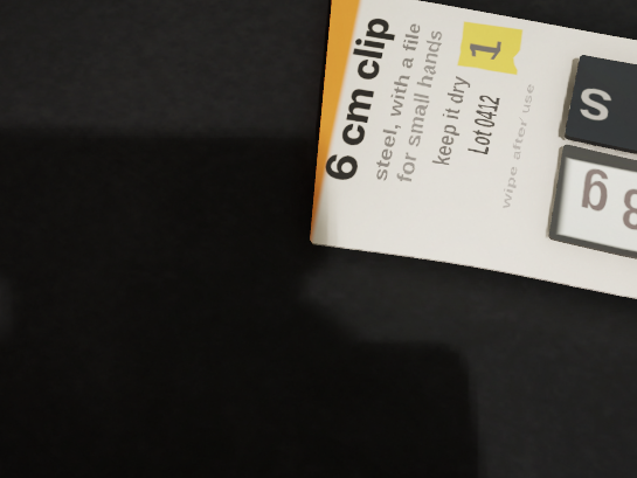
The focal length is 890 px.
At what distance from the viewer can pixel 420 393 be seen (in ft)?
0.577

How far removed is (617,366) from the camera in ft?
0.580

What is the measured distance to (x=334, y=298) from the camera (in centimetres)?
18.3

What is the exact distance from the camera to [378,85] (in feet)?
0.638

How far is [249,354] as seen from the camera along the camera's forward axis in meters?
0.179

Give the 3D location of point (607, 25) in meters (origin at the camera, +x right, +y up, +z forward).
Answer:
(0.067, 0.050, 0.205)

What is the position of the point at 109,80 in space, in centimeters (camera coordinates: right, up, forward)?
(-4.8, 3.6, 20.2)

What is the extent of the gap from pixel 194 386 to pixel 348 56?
0.080 metres

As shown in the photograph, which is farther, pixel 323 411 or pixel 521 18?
pixel 521 18

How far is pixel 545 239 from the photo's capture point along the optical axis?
18.0 centimetres

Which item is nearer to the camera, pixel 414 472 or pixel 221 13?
pixel 414 472

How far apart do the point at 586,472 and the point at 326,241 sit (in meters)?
0.068

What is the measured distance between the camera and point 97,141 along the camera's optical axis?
0.646 feet

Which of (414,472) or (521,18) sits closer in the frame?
(414,472)

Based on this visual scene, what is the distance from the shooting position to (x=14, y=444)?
174mm

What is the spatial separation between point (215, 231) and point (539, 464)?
81 millimetres

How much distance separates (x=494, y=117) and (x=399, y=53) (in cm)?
2.6
